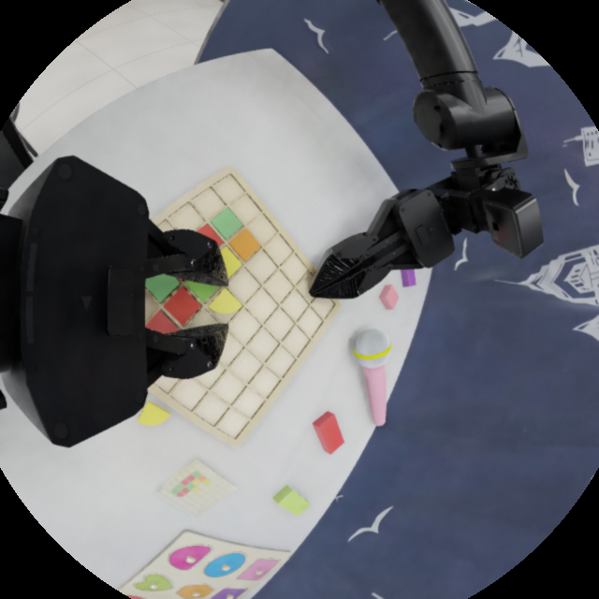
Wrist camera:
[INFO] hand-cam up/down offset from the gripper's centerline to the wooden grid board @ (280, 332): 3.0 centimetres down
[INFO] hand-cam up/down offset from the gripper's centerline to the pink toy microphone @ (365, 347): 5.4 centimetres down
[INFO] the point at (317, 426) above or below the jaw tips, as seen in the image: below
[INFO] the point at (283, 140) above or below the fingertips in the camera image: above
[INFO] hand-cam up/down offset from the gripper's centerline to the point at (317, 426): 15.3 centimetres down
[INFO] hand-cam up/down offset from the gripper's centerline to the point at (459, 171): 16.2 centimetres up
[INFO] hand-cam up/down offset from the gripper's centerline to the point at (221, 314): 1.0 centimetres down
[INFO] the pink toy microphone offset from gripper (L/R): 13.7 centimetres right
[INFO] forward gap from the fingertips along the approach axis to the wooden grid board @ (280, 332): 5.9 centimetres
